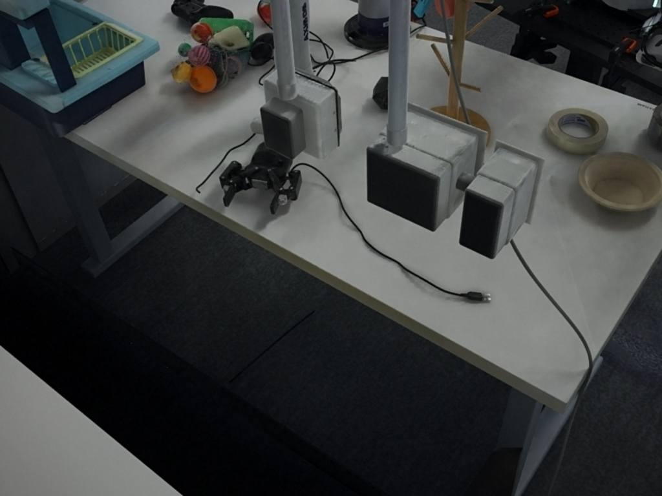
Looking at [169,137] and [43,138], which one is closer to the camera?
[169,137]

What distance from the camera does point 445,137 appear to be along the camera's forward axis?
95.2 cm

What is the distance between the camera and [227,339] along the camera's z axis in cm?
211.0

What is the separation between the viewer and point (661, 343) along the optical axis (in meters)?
2.032

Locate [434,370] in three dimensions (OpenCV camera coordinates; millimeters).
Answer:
(280, 330, 2008)

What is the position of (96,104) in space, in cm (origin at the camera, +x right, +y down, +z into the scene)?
(-50.8, -31.2, 161.5)

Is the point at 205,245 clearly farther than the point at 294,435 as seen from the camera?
Yes

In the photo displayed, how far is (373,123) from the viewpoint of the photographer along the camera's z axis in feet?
5.137

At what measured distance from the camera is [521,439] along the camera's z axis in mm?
1403

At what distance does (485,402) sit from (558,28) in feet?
3.107

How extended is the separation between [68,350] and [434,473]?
107.1 centimetres

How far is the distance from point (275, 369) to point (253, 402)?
4.47 inches

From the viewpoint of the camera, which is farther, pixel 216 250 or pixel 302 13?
pixel 216 250

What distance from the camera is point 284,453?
6.122 ft

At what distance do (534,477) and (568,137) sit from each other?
0.837m

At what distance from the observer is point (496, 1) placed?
1.832 meters

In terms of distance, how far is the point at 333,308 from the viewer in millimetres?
2167
